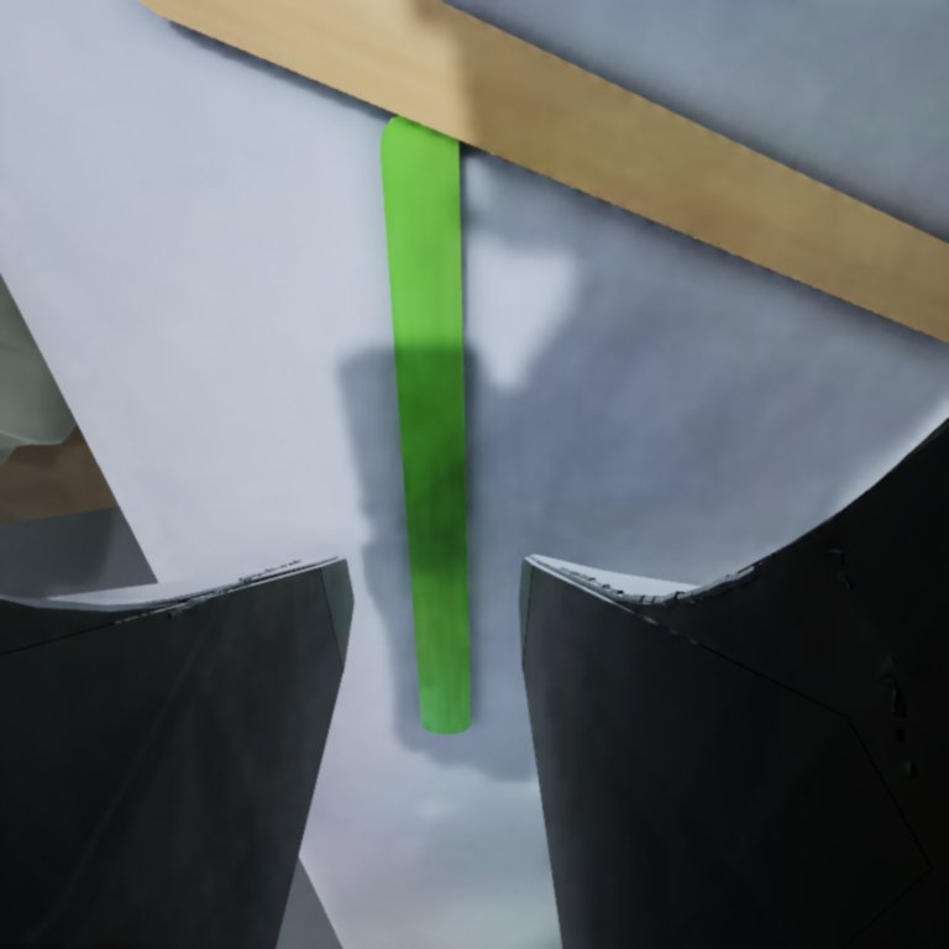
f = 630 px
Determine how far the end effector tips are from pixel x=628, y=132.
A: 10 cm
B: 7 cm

B: 7 cm

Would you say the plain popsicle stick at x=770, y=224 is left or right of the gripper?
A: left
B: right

B: right

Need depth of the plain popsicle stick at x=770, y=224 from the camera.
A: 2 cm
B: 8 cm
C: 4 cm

B: 8 cm

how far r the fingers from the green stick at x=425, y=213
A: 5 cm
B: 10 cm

A: 5 cm

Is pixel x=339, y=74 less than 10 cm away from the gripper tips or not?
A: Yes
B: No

A: Yes

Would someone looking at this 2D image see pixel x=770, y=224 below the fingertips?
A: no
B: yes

A: no

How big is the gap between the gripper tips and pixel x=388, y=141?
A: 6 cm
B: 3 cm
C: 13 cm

A: 6 cm

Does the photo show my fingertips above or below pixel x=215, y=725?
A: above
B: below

A: above

